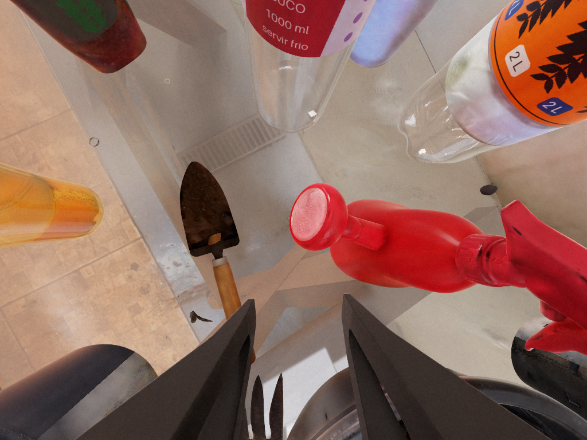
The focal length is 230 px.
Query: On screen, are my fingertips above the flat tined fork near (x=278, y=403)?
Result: yes
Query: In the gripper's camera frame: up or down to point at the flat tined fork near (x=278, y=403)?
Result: down
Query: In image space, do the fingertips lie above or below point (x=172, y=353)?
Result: above
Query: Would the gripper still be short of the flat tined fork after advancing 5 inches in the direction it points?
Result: no
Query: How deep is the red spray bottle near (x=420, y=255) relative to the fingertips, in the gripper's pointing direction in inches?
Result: 2.4
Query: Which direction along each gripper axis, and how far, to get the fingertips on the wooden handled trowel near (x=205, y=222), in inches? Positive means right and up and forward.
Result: [-4.4, -1.4, 6.9]
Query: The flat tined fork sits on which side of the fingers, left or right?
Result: left
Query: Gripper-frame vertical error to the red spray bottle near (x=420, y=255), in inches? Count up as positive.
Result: -0.4
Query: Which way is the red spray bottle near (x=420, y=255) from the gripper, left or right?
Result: right
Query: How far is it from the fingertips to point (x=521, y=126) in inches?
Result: 8.6
